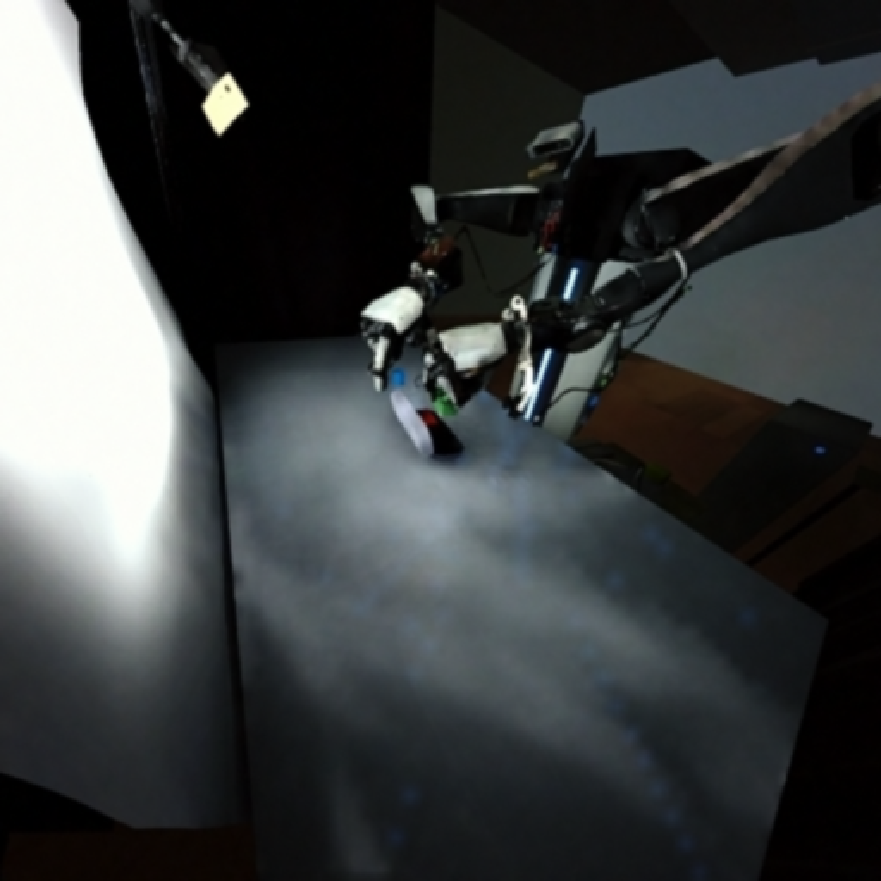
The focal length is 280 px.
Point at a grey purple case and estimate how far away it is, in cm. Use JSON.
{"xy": [446, 441], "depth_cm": 56.2}
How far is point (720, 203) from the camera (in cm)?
42.8
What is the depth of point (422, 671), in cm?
26.5
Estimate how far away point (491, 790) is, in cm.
21.2
